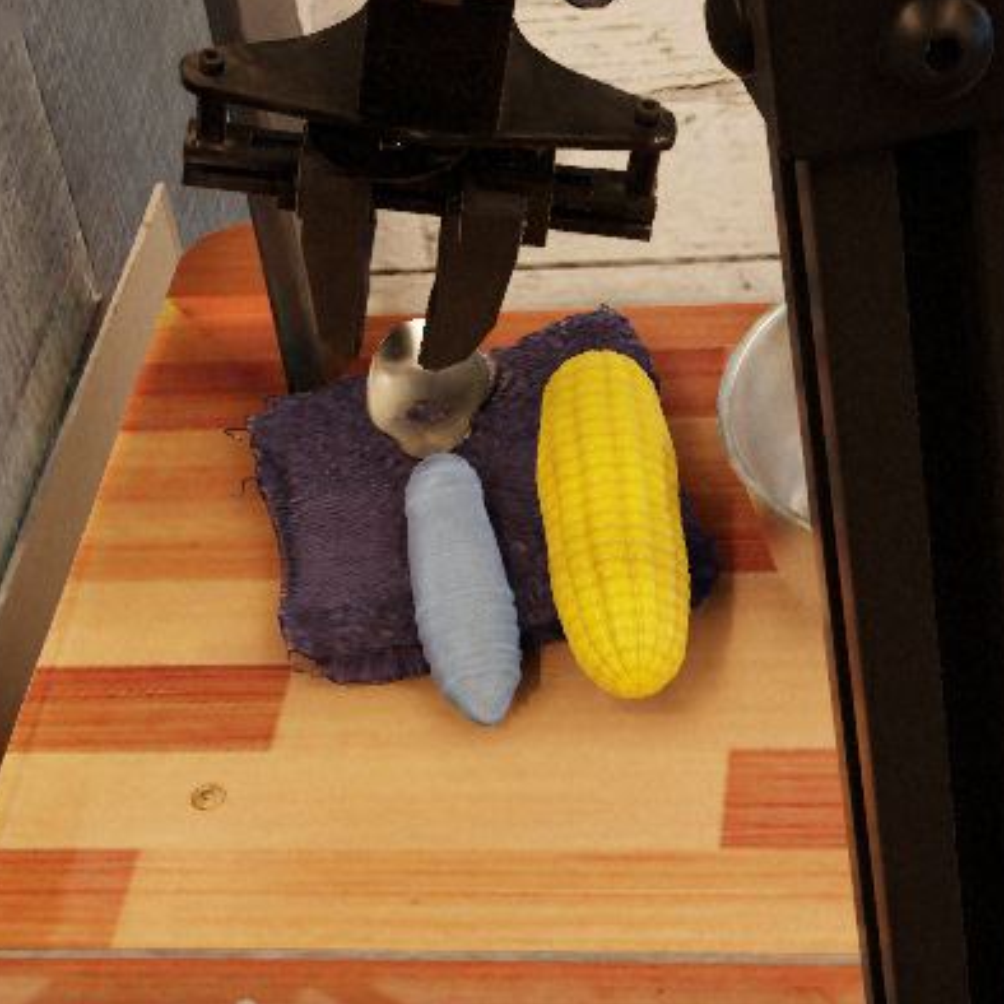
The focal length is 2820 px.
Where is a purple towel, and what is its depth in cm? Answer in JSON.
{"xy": [352, 574], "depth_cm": 68.6}
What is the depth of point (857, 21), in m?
0.21
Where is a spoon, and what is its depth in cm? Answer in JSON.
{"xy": [465, 579], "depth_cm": 66.0}
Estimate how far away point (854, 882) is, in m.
0.28
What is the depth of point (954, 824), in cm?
25.5
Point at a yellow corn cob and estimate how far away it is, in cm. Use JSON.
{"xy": [592, 442], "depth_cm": 65.3}
